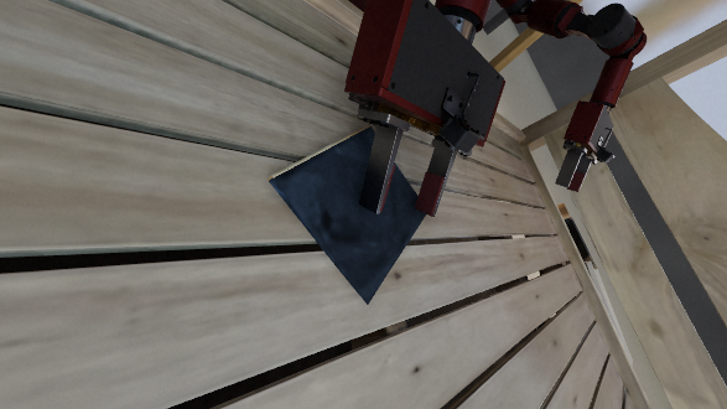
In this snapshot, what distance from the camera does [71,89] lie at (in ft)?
0.53

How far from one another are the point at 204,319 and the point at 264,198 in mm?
75

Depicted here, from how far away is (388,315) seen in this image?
0.752 feet

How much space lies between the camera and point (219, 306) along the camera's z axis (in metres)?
0.17

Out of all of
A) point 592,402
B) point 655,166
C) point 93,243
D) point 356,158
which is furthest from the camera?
point 655,166

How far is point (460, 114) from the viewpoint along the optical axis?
240 millimetres

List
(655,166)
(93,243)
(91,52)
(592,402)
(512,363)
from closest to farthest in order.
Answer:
(93,243), (91,52), (512,363), (592,402), (655,166)

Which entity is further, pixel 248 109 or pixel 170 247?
pixel 248 109

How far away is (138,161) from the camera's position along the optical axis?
166 mm

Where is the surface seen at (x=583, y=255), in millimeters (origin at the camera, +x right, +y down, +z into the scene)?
(914, 208, 1022)

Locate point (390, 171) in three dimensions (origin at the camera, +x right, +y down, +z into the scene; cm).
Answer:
(2.7, -2.8, 22.5)

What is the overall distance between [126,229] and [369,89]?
0.15 meters

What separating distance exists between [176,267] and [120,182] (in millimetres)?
49

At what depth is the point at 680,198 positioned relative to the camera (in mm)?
489

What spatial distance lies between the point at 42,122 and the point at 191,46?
9.8 cm

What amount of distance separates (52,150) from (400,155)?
25.9 cm

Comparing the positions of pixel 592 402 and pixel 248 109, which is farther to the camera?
pixel 592 402

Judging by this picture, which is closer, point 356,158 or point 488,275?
point 356,158

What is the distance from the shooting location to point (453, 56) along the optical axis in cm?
21.1

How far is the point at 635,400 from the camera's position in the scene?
54.3 centimetres

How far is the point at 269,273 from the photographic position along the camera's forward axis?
186 millimetres

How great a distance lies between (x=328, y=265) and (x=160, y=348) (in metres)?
0.10

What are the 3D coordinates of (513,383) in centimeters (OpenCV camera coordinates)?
(17.3, 19.8, 30.1)
